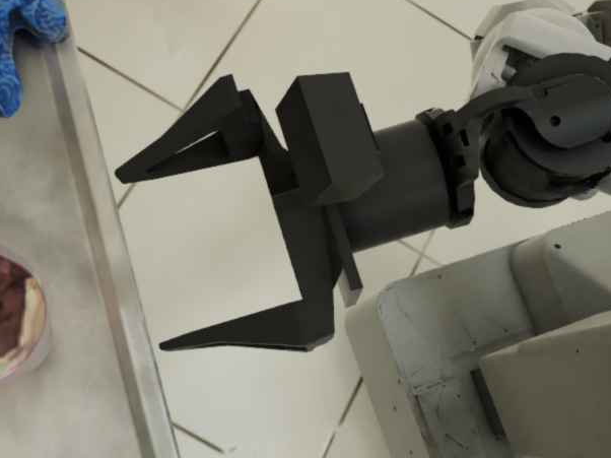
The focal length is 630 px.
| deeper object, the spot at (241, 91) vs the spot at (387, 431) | The spot at (387, 431). |
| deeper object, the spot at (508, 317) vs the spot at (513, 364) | The spot at (508, 317). |
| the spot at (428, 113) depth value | 31.5 centimetres. |
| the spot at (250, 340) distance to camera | 28.8 centimetres. |
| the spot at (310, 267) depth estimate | 28.9 centimetres. |
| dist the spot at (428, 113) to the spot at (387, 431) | 97.3 centimetres. |
